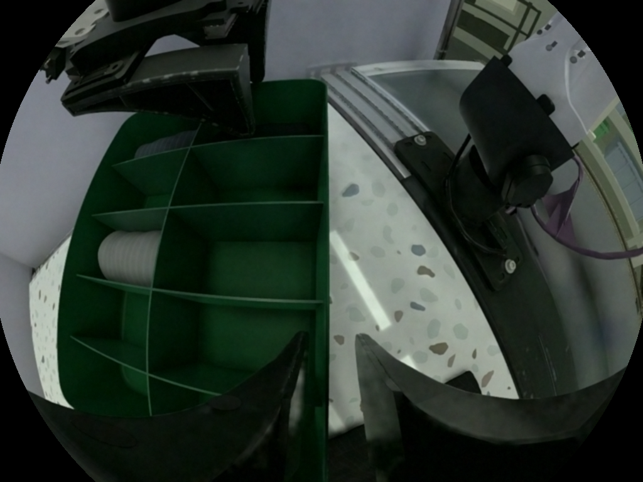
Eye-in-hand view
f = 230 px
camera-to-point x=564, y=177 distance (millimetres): 248
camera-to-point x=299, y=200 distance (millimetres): 221
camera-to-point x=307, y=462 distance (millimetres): 98
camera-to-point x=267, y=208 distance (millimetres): 146
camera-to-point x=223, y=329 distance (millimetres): 178
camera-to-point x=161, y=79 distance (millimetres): 59
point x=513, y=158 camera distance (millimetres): 101
